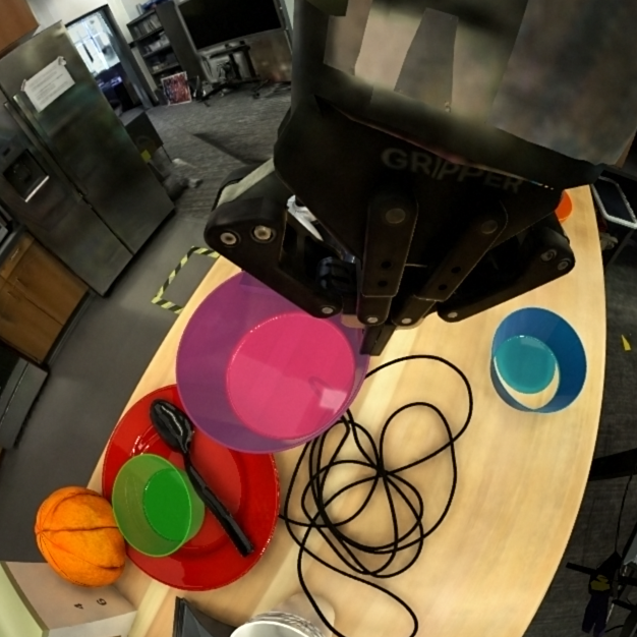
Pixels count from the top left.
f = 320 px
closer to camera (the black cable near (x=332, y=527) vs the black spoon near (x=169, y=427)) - the black cable
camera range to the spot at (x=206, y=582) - 245 millimeters
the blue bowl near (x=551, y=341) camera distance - 311 millimeters
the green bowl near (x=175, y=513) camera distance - 306 millimeters
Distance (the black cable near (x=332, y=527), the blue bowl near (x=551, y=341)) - 322 millimeters
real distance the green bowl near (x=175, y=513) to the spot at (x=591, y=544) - 1565 millimeters
